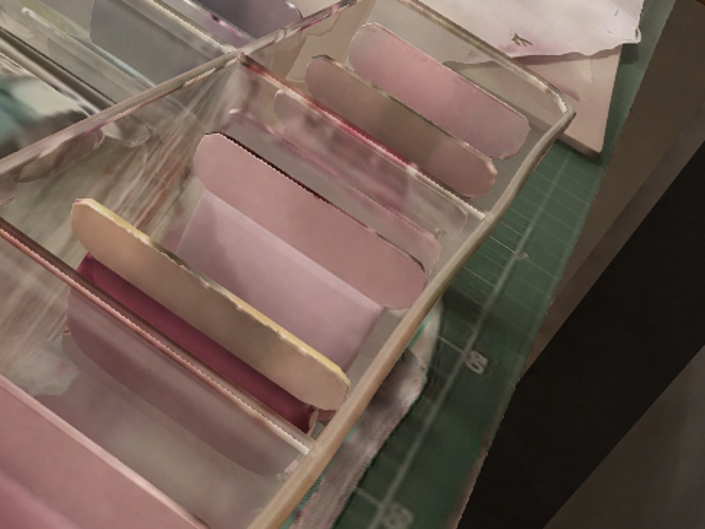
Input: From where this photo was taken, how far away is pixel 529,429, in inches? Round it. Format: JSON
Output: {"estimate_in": 29}
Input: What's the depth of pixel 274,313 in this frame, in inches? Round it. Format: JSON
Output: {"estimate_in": 6}
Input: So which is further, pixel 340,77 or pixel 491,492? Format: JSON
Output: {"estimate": "pixel 491,492"}
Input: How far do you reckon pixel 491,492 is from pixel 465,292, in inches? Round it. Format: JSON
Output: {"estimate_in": 22}
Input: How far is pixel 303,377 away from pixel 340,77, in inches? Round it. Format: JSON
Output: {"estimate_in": 3}
